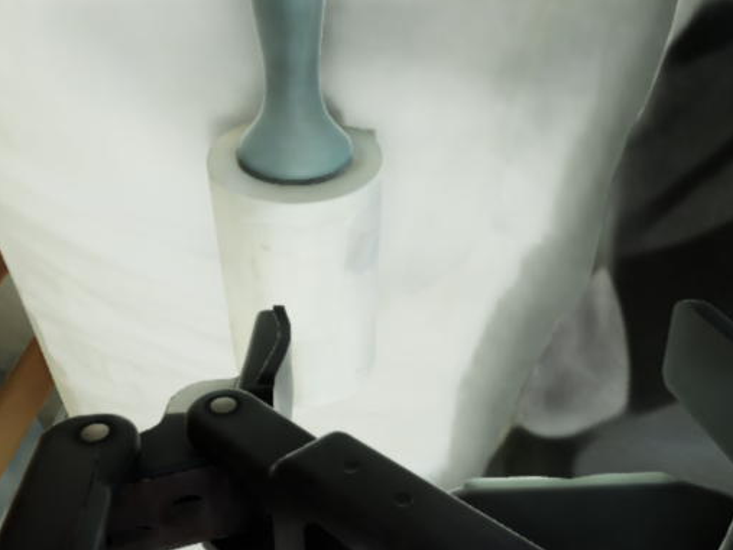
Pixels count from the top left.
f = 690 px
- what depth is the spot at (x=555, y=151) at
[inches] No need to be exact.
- 10 inches.
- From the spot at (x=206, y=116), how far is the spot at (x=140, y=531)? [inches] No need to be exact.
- 8 inches.
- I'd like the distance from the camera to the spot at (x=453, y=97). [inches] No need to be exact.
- 10 inches.
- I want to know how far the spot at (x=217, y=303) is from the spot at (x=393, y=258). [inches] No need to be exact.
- 4 inches.
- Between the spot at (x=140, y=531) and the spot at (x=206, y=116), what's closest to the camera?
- The spot at (x=140, y=531).
